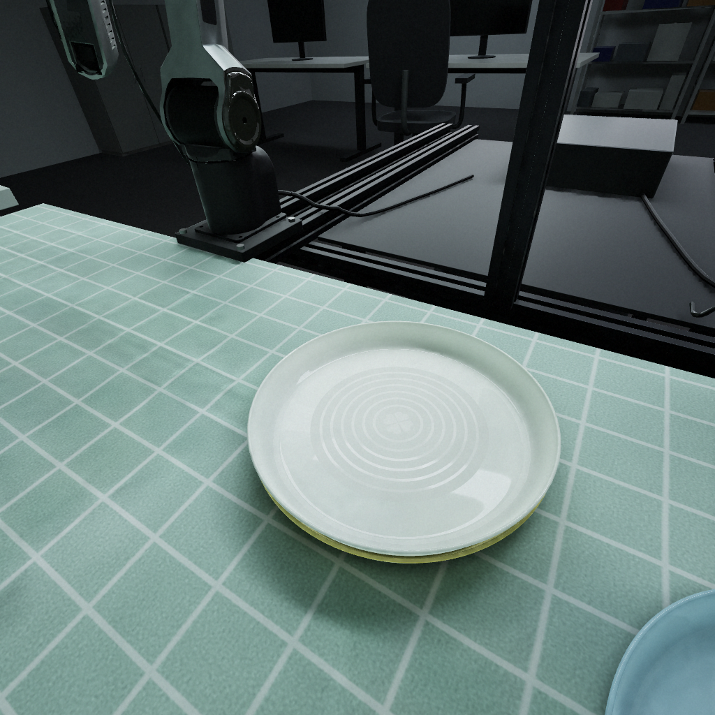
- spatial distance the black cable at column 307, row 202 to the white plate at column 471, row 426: 44 centimeters
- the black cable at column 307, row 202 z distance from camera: 57 centimeters
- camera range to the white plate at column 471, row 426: 25 centimeters
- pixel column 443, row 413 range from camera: 26 centimeters
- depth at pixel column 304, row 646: 18 centimeters
